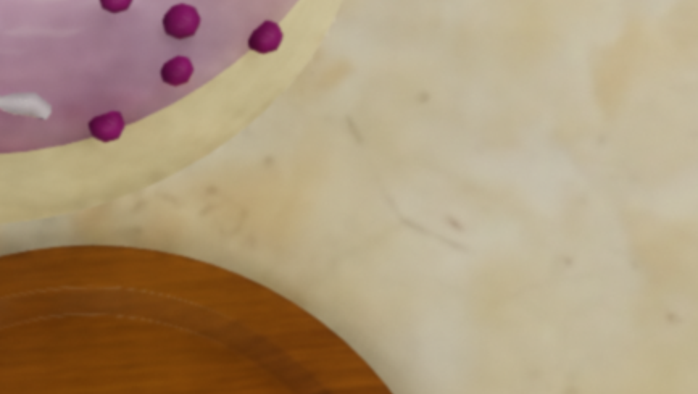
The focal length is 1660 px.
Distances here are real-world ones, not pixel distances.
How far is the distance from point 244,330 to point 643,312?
0.209 feet

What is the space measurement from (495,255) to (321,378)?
0.135ft

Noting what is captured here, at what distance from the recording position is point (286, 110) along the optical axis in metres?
0.28

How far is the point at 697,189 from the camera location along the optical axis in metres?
0.28

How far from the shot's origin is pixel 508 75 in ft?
0.93

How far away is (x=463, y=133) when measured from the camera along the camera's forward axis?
0.913 feet

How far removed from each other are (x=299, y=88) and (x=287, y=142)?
0.036 feet

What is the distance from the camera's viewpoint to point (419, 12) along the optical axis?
0.29 meters

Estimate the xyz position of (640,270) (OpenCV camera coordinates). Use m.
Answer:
(0.046, 0.012, 0.267)

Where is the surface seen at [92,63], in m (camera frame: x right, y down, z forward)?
(-0.018, -0.010, 0.120)

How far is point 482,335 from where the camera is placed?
0.26 m

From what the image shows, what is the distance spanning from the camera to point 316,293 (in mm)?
262

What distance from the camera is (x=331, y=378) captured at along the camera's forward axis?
241 millimetres

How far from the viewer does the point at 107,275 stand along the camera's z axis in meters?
0.25

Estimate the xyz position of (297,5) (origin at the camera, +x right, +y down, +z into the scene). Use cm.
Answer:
(-0.4, -1.5, 13.2)
